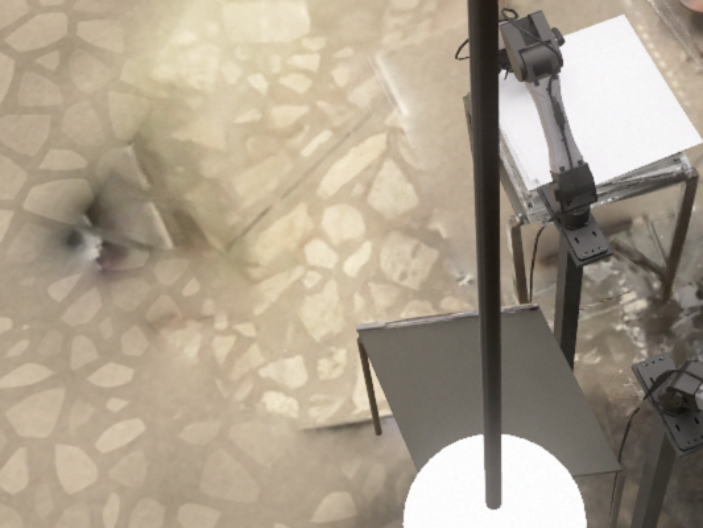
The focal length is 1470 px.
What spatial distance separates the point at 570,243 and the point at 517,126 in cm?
35.7

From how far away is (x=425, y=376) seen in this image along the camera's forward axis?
3.283 metres

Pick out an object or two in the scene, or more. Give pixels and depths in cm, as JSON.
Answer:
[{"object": "white sheet", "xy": [623, 28], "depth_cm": 339.7}, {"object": "metal stand", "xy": [677, 232], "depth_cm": 361.6}]

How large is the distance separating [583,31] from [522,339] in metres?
0.734

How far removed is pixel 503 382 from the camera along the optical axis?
3.259 meters

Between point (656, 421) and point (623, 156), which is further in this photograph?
point (623, 156)

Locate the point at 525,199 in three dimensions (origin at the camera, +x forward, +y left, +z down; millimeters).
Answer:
(3304, -392, -144)

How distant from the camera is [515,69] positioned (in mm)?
2965

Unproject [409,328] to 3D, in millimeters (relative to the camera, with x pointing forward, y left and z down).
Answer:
(3346, -132, 146)

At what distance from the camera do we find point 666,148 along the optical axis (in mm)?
3225

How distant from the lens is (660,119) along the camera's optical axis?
3.263 meters

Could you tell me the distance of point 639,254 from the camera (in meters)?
3.896

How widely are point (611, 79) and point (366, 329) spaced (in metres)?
0.794

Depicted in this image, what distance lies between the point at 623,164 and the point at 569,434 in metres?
0.602

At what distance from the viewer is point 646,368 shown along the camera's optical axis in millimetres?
2912

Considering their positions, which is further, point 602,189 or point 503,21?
point 602,189

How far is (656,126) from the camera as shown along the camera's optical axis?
10.681ft
